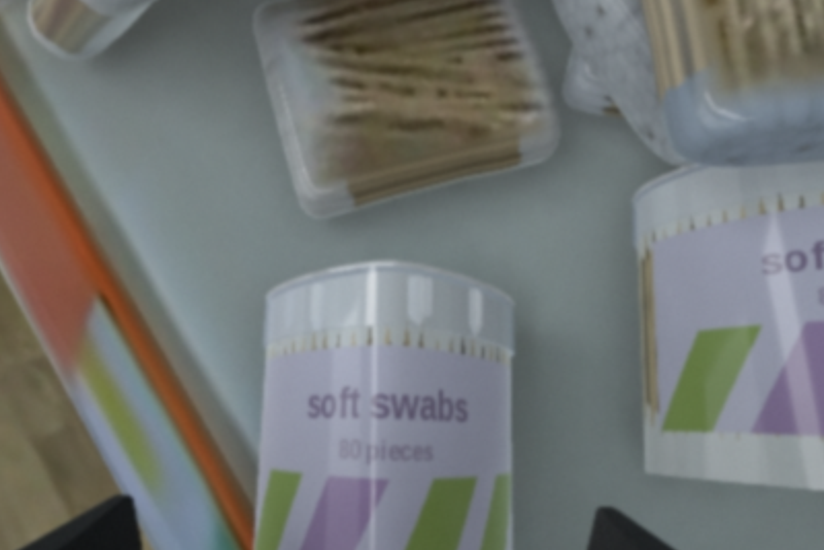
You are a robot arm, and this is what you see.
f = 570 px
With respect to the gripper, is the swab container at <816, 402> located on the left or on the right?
Right.

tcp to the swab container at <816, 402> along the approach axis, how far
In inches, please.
0.7 in.

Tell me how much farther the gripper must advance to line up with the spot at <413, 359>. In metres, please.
0.018 m.

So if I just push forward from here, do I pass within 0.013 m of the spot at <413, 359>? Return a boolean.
False

